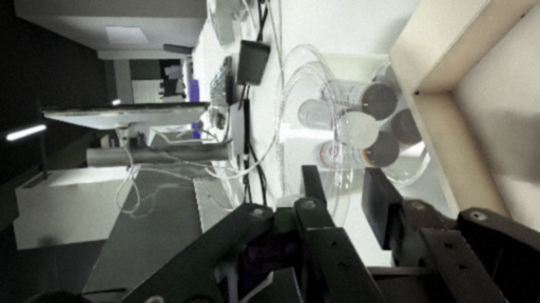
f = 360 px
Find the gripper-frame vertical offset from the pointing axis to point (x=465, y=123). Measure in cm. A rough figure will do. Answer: Up: 2 centimeters.
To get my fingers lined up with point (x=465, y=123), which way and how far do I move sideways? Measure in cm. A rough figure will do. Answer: Right: 8 centimeters.
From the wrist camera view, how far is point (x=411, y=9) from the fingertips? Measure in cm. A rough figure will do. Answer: 14 centimeters.
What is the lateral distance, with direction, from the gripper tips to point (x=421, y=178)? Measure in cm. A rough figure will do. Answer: Right: 7 centimeters.
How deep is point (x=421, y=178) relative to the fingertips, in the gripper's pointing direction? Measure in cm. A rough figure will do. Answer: 7 centimeters.
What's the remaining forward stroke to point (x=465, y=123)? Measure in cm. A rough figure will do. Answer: 4 centimeters.
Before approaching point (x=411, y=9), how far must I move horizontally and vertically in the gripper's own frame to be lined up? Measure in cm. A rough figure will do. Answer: Right: 6 centimeters, up: 8 centimeters.
